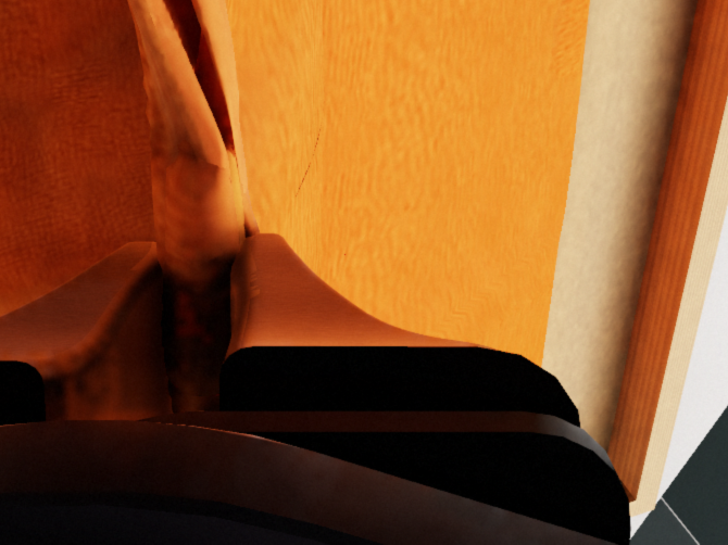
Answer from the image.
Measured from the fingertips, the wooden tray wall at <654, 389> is 24.0 centimetres away.
